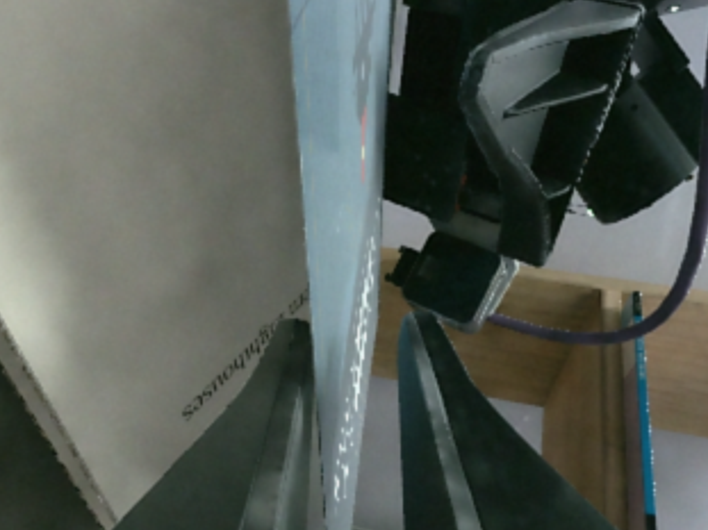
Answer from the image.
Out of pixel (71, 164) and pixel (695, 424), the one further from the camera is pixel (695, 424).
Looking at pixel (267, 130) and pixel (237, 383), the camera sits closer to pixel (267, 130).
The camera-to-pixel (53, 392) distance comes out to 11.1 centimeters.
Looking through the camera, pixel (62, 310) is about 10.8 centimeters away.
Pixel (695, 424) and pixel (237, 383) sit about 54.7 centimeters from each other.
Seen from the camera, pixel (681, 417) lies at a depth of 54.7 centimeters.
